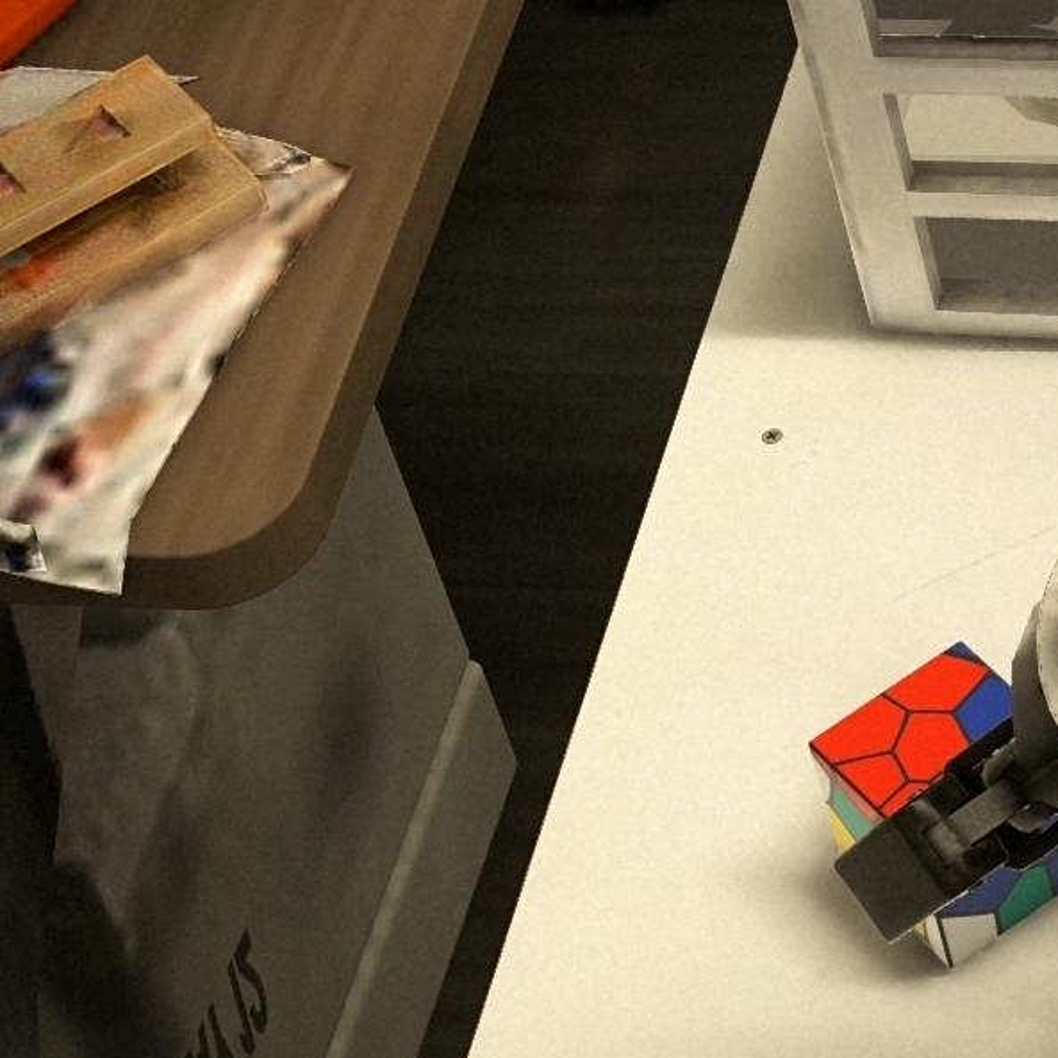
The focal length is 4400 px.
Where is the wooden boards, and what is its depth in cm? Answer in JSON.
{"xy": [104, 165], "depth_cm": 166.2}
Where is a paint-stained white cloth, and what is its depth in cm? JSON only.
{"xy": [56, 502], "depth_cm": 160.5}
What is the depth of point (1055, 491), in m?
1.421
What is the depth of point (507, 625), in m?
2.607
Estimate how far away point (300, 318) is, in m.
1.653
